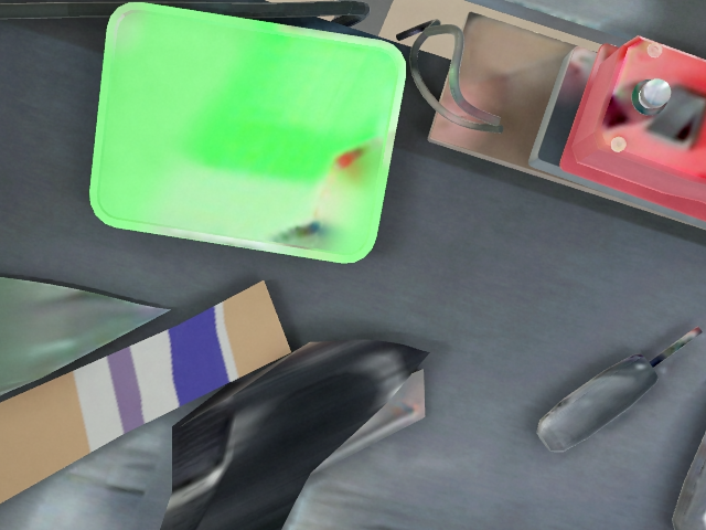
Operator: please estimate depth for the striped flat packet located at 120,389
Roughly is fine. Use a full sentence.
Robot: By my estimate, the striped flat packet located at 120,389 is 0.82 m from the camera.
Operator: please estimate depth for point 328,124
Roughly is fine. Use a full sentence.
Robot: By my estimate, point 328,124 is 0.82 m from the camera.
Operator: please estimate depth for the greenish-grey pointed sheet located at 2,340
Roughly is fine. Use a full sentence.
Robot: By my estimate, the greenish-grey pointed sheet located at 2,340 is 0.82 m from the camera.
Operator: please estimate depth for point 281,197
Roughly is fine. Use a full sentence.
Robot: By my estimate, point 281,197 is 0.81 m from the camera.
Operator: please estimate depth for point 650,116
Roughly is fine. Use a full sentence.
Robot: By my estimate, point 650,116 is 0.76 m from the camera.
Operator: please estimate depth for point 694,493
Roughly is fine. Use a full sentence.
Robot: By my estimate, point 694,493 is 0.83 m from the camera.
Operator: Camera-to-point 224,446 range? Roughly is fine. Tell me briefly.
Robot: Point 224,446 sits 0.83 m from the camera.
Operator: What's the depth to point 580,81? Roughly is fine. Use a full sentence.
Robot: Seen from the camera, point 580,81 lies at a depth of 0.81 m.
